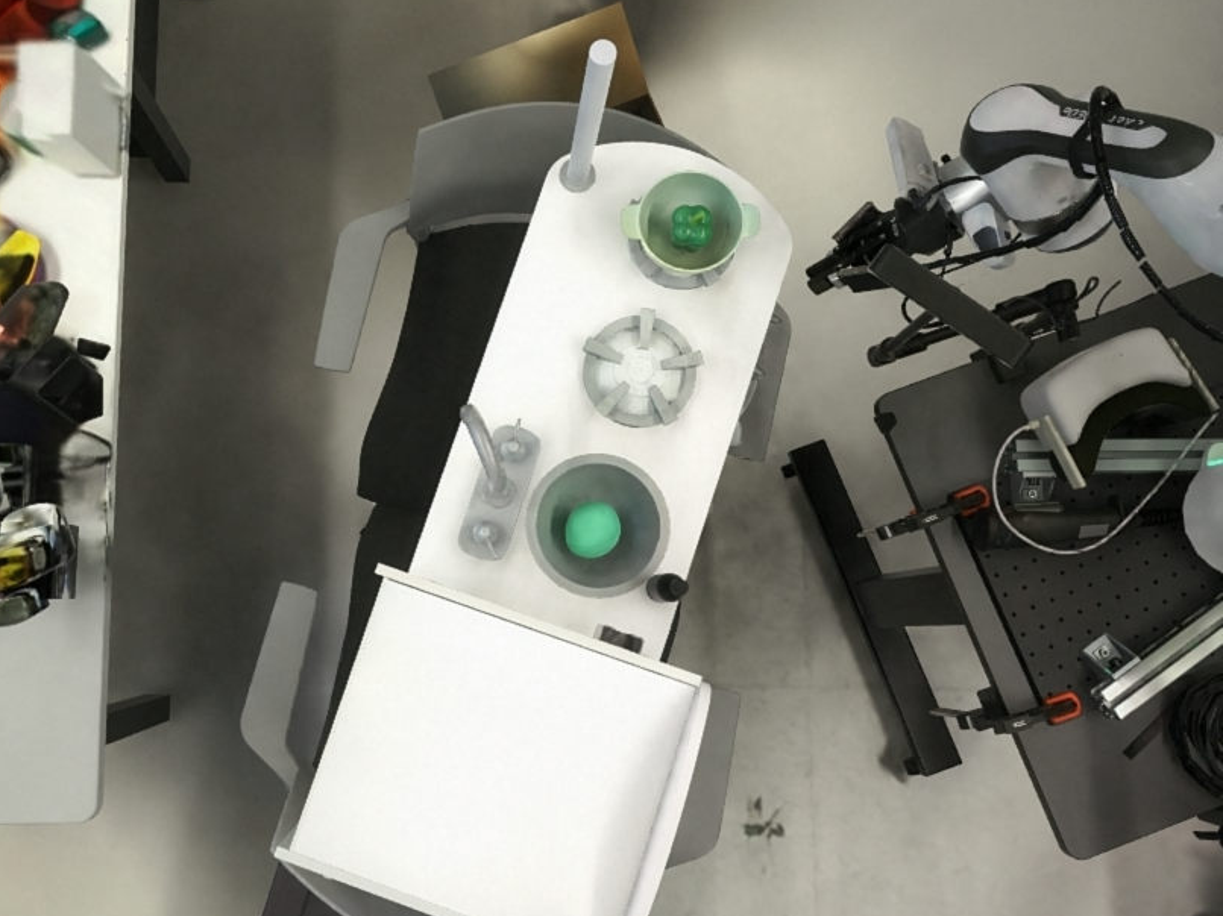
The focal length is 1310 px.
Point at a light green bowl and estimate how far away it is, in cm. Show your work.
Pixel: (697, 188)
Opposite edges: (649, 255), (730, 188)
Size in pixels = √((730 - 649)² + (255 - 188)²) = 105 px
Real size ≈ 12.2 cm
Depth = focal length · real size / size in pixels = 1310 · 12.2 / 105 = 152.2 cm
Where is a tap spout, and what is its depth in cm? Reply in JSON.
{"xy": [478, 428], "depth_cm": 135.5}
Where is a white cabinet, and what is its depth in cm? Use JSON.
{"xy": [682, 778], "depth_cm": 104.5}
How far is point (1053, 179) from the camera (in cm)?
126.0
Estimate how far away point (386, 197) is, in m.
2.48
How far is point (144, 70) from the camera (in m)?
2.42
